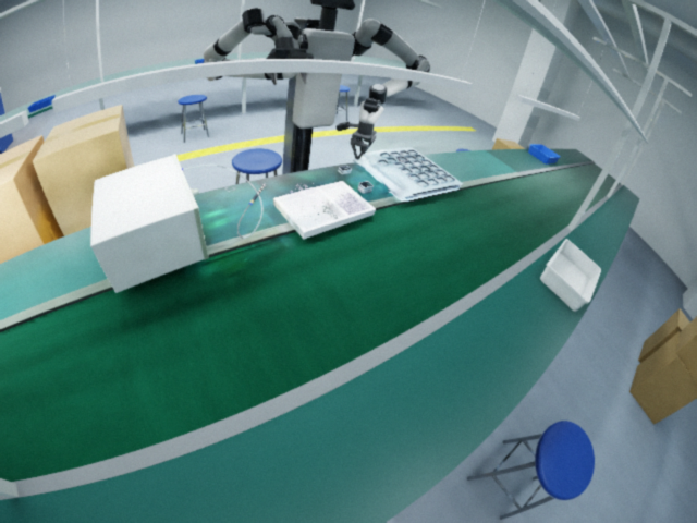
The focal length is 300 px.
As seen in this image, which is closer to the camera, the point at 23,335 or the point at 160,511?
the point at 160,511

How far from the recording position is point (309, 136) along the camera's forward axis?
4.295ft

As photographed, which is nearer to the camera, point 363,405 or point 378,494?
point 378,494

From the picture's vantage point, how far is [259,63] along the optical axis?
0.567 metres

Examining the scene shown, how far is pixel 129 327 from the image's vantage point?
0.557m

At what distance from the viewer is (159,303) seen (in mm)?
621

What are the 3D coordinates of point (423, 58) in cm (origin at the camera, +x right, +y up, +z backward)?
(30.8, 83.9, -103.1)

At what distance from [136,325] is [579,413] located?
2.040 m

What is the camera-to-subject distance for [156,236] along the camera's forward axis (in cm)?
57.0

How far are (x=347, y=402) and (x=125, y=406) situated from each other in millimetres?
451

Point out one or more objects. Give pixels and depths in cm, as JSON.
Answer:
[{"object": "white divided tray", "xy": [298, 199], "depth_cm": 95.9}, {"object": "pale sheet", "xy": [394, 177], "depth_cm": 111.5}, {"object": "stool", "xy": [566, 470], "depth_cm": 64.6}, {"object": "bin", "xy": [572, 290], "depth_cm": 79.2}, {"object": "white box", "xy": [153, 205], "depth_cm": 58.1}]

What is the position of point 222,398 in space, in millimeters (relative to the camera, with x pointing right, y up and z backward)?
(-241, -262, -507)

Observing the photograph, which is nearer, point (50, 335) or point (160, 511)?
point (160, 511)

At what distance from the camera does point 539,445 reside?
28.48 inches

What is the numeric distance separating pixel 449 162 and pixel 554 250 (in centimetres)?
67.7

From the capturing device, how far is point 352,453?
466mm

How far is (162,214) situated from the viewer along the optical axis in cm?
56.6

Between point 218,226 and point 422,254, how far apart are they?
61.0 centimetres
